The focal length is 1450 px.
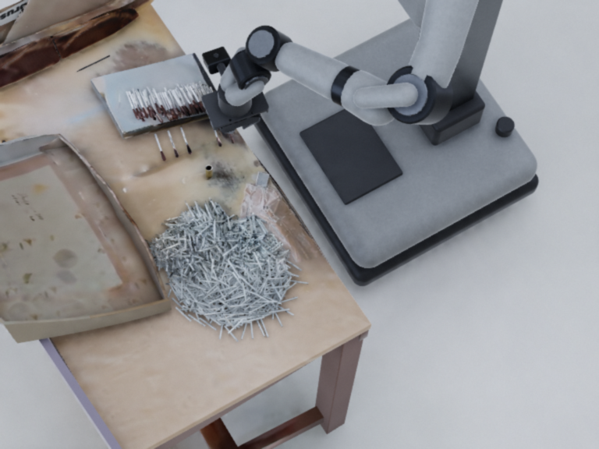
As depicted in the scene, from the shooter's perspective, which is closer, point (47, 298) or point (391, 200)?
point (47, 298)

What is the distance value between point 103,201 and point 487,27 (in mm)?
846

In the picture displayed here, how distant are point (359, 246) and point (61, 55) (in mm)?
818

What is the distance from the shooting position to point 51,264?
248.6cm

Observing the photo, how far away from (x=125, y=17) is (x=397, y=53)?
0.822 meters

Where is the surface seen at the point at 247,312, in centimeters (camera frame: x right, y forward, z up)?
(-8.9, 249.6, -15.1)

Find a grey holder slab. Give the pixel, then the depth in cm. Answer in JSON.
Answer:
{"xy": [154, 76], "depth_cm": 264.4}

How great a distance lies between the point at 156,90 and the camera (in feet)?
8.640

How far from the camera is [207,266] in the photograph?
8.262 ft

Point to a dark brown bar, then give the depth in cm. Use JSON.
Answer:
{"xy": [97, 31], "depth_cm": 266.4}

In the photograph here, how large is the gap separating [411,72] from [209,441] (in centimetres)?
116.3

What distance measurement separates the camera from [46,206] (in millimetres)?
2538

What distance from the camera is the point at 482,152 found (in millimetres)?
3212

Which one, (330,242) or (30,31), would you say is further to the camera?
(330,242)

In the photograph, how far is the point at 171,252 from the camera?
8.312 feet

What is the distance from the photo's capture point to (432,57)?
85.35 inches

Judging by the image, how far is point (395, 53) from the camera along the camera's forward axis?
10.820ft

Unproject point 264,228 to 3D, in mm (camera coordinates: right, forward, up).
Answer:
(-62, 2559, -6)

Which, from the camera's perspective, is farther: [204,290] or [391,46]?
[391,46]
